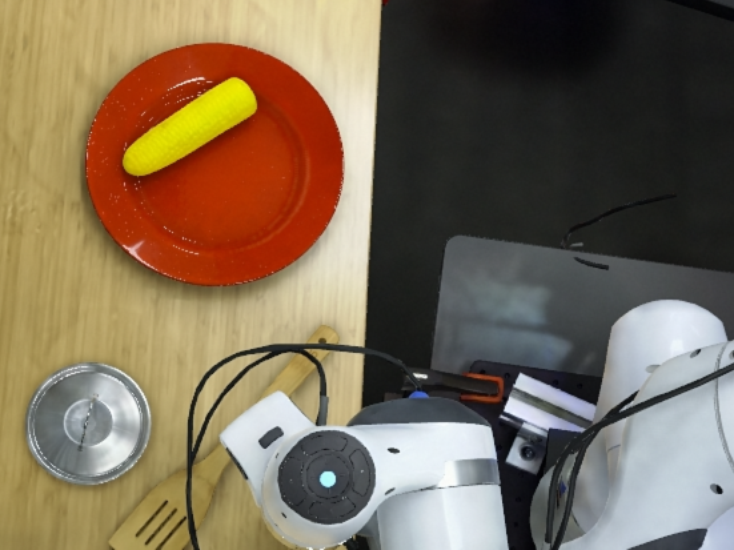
The actual length of the yellow corn at pixel <235, 100> is close to 15 cm.
From the image, the width of the yellow corn at pixel <235, 100> is estimated at 4 cm.
Measured across, the silver pot lid at pixel <111, 422> comes to 12 cm.
In the real scene, the yellow corn at pixel <235, 100> and the silver pot lid at pixel <111, 422> are separated by 34 cm, point to point.
